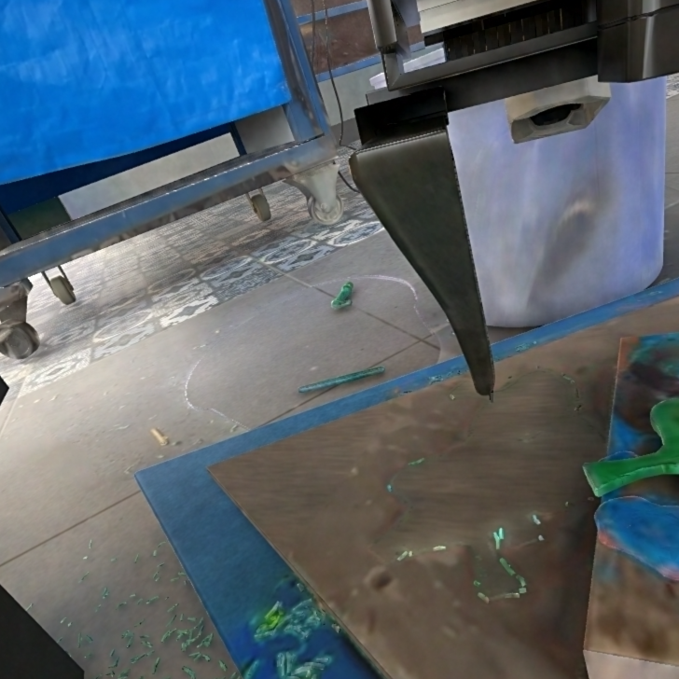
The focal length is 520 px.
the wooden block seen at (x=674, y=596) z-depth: 113 mm
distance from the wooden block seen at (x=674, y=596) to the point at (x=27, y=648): 238 mm
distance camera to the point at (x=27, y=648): 215 mm
